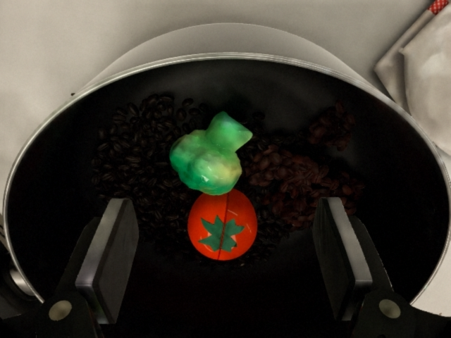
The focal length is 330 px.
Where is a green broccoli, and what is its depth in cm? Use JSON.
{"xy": [216, 170], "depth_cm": 20.9}
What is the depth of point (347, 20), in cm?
21.5
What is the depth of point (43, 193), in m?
0.204
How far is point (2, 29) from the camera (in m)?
0.218
